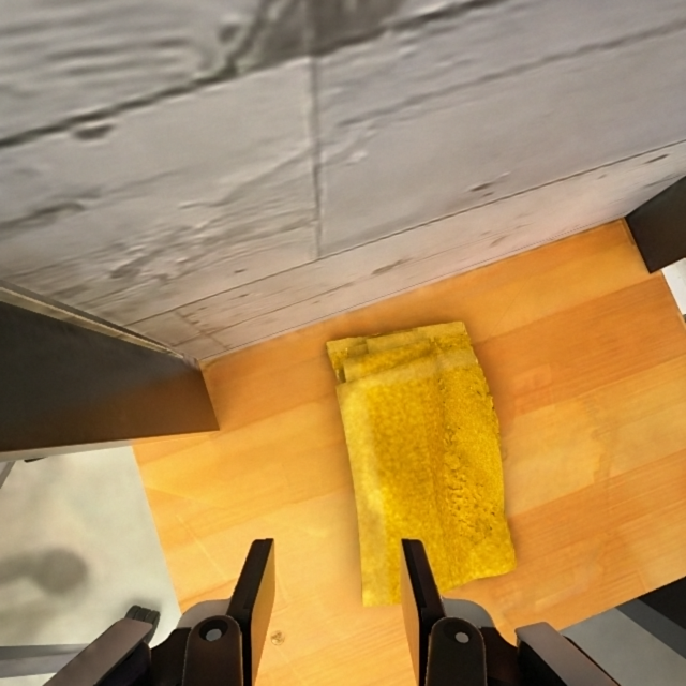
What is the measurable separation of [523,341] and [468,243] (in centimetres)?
10.0

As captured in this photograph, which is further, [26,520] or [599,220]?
[26,520]

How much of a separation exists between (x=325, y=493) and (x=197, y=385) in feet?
0.36

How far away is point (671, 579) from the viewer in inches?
11.51

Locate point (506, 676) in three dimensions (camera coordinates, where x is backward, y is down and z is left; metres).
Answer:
(-0.093, 0.072, -0.035)

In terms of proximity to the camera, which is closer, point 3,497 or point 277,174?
point 277,174

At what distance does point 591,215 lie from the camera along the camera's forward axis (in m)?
0.28

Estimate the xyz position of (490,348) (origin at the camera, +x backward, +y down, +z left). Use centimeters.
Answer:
(-30.8, 0.4, -10.5)

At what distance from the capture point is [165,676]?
93 millimetres

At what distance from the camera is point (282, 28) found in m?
0.07

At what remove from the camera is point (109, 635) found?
96 millimetres

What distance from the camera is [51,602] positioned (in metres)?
0.81

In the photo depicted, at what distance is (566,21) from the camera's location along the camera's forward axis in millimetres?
98

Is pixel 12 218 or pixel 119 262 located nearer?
pixel 12 218

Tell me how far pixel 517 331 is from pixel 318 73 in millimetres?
262

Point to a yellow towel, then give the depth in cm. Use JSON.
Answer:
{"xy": [447, 494], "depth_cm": 28.2}

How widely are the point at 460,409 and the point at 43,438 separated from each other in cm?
22.5

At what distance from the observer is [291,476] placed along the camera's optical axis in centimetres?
29.2
